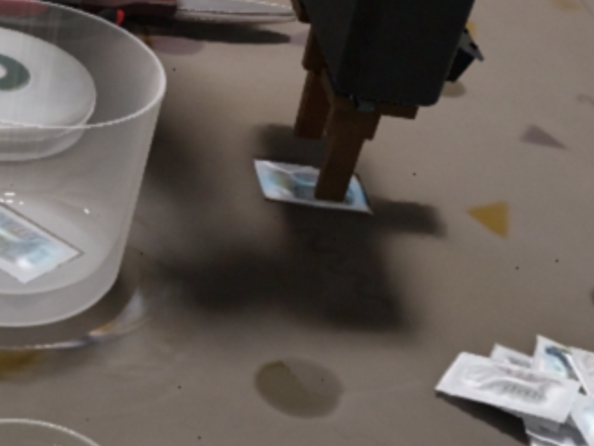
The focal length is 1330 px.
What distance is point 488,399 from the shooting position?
1.712ft

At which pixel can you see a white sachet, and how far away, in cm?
(508, 378), 53.3 cm

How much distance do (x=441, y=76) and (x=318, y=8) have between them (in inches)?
2.75

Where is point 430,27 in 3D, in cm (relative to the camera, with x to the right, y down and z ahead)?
(5.2, -7.6, 52.2)

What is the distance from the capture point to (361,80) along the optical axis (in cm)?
53.1

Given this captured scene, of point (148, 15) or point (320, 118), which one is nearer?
point (320, 118)

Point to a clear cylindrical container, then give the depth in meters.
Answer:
(22,102), 0.545 meters

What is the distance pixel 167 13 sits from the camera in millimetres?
731

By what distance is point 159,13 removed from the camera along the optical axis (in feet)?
2.396

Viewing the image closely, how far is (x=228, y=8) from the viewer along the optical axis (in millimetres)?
752

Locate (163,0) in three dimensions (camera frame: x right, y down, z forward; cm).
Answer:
(-7.2, -12.0, 73.0)

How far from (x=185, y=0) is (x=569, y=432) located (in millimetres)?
349

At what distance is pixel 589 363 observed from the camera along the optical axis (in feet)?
1.822

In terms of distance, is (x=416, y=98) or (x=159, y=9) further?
(x=159, y=9)

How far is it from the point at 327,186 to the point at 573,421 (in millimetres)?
156

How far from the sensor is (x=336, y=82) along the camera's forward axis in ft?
1.766

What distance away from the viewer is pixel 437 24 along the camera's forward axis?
0.521 m

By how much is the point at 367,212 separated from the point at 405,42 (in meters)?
0.125

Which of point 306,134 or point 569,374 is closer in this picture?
point 569,374
